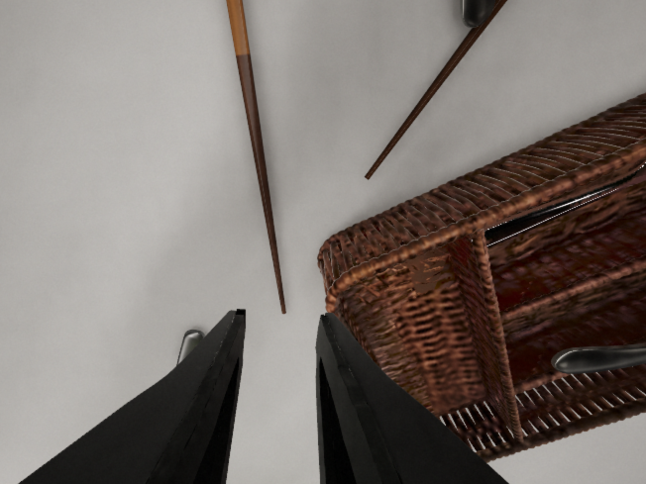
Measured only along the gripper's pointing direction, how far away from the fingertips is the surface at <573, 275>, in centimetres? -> 7.7 centimetres.
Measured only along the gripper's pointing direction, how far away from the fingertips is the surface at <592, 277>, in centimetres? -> 6.9 centimetres.
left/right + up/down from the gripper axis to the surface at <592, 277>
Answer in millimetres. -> 185 millimetres right / 33 millimetres down.
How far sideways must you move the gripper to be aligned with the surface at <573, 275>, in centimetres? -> 18.2 centimetres right.
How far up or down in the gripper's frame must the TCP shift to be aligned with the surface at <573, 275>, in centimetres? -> 3.7 centimetres down.
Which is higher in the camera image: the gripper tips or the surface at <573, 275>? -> The surface at <573, 275>.
